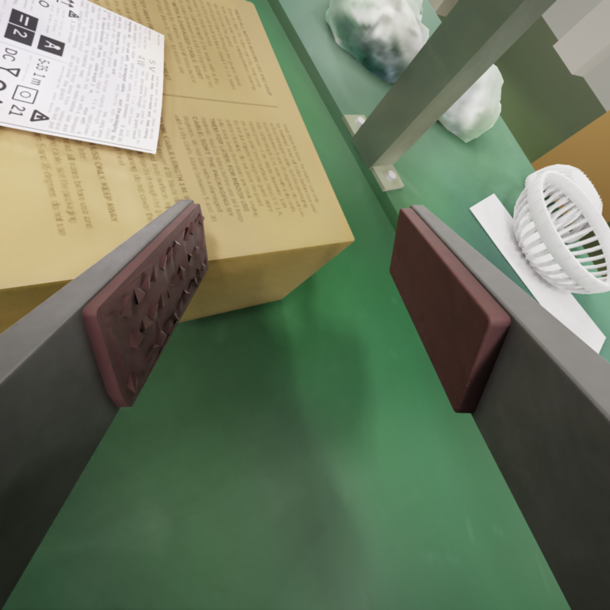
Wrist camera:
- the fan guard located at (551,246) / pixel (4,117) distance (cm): 47
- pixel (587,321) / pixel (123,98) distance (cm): 58
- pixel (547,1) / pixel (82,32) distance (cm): 29
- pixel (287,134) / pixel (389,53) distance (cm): 33
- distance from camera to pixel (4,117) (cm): 12
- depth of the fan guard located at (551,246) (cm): 39
